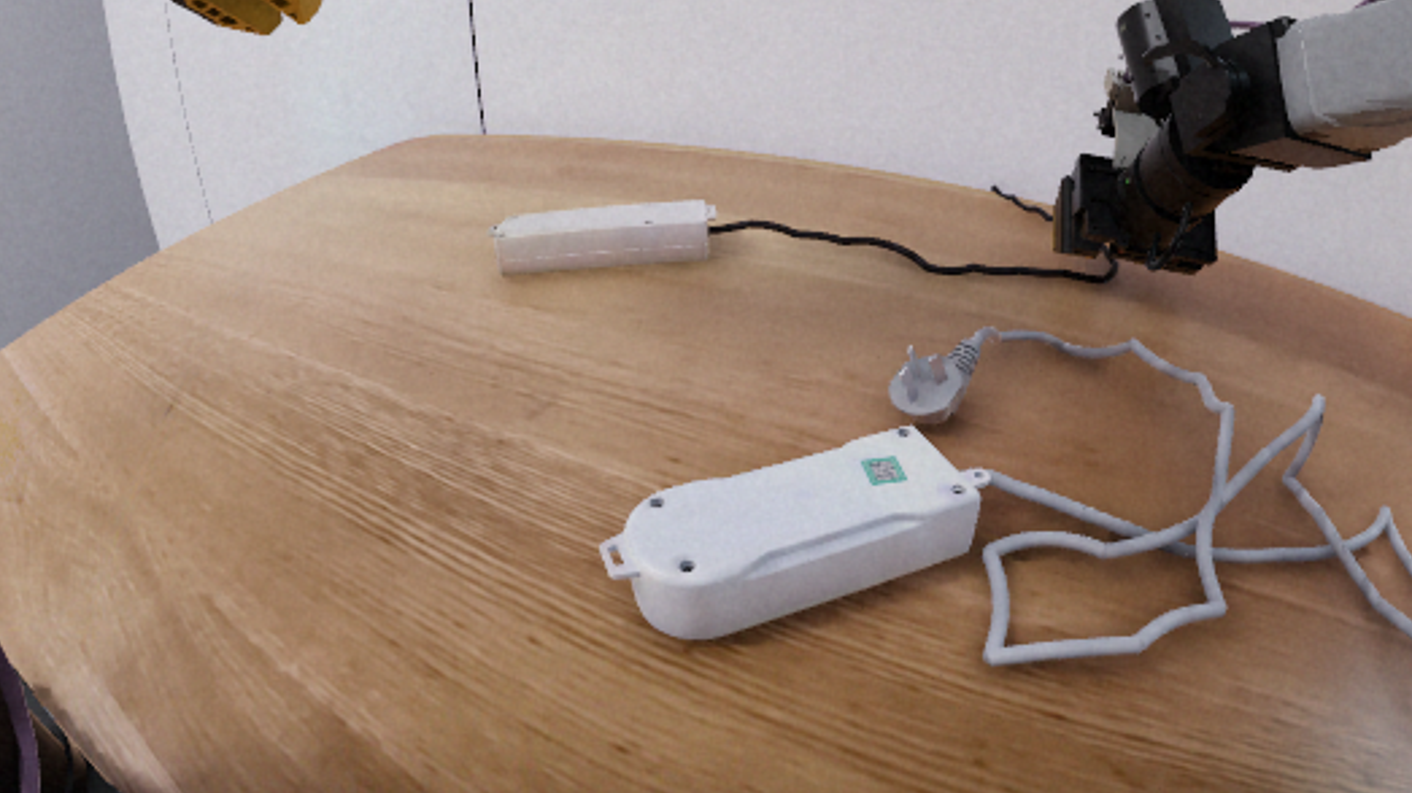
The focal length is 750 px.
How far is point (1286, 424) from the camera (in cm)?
38.3
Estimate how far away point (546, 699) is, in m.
0.24
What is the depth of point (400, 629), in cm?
25.6
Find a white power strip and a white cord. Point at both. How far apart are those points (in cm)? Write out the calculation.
White power strip: at (687, 559), depth: about 24.5 cm
White cord: at (935, 392), depth: about 34.8 cm
Offset in the image plane: about 12.2 cm
Depth offset = 34.8 - 24.5 = 10.3 cm
Distance = sqrt(offset in the image plane^2 + depth offset^2) = sqrt(12.2^2 + 10.3^2) = 16.0 cm
